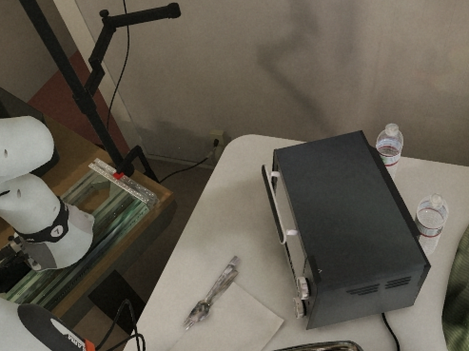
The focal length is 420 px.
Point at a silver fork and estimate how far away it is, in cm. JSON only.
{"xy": [223, 275], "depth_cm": 98.9}
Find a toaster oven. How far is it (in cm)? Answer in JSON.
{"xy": [379, 266], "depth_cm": 74.4}
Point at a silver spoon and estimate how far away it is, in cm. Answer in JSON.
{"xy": [197, 312], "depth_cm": 94.1}
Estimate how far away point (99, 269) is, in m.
1.07
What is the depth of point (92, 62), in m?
1.09
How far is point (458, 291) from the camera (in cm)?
86.5
